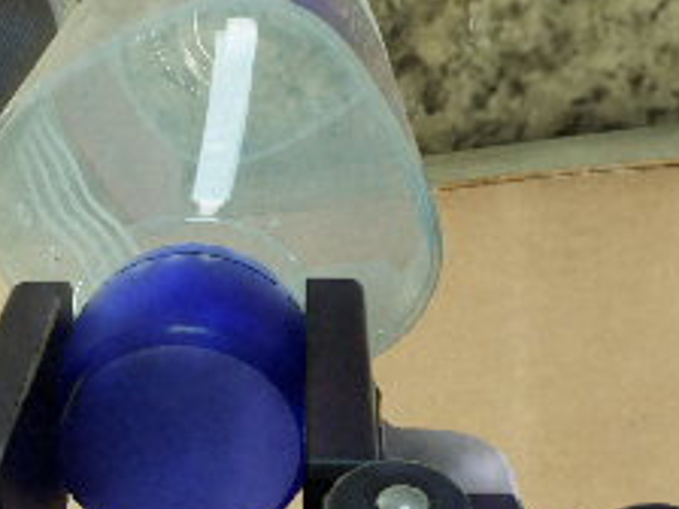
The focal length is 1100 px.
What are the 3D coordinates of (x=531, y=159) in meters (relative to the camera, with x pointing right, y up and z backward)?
(0.054, 0.027, -0.312)

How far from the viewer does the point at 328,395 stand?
0.353 ft

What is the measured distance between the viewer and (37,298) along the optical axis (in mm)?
123

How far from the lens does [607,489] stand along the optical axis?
1.294 ft

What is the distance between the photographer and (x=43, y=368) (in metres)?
0.114

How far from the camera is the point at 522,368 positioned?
370 mm

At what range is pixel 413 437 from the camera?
0.351 ft

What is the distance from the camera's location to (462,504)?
0.297ft

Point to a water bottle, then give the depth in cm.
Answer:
(216, 101), 14.5 cm

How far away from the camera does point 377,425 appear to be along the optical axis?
0.108 metres

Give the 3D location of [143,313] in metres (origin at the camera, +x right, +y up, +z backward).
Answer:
(-0.021, -0.006, -0.115)

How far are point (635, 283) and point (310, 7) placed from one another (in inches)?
8.84
